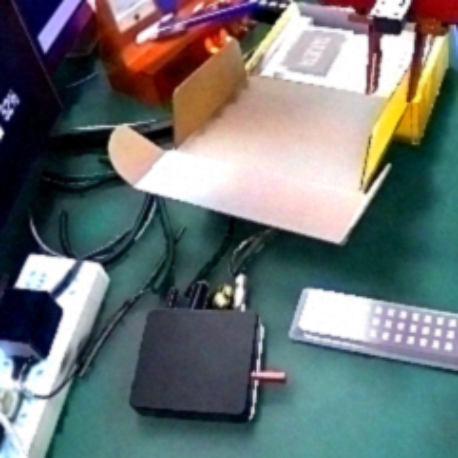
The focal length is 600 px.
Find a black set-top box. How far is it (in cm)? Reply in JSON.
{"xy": [192, 363], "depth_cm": 51.8}
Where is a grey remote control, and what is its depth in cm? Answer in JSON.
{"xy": [373, 333], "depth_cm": 52.3}
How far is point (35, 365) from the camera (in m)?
0.524
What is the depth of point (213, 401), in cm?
49.2
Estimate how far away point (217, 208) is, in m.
0.528
